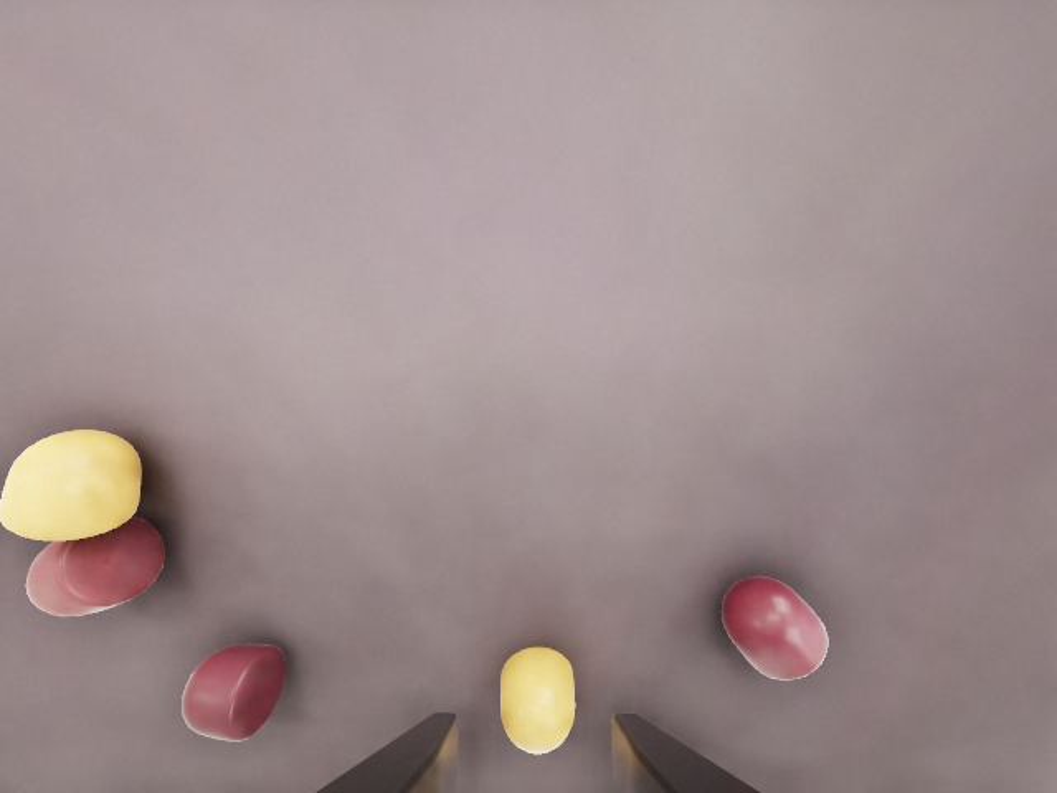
Could you tell me the width of the yellow candy located at (540, 699)?
12 mm
From where this photo was taken, how far away is the red candy located at (96, 559)?
57 mm
How far back from the lens is the yellow candy located at (540, 699)?
64 mm
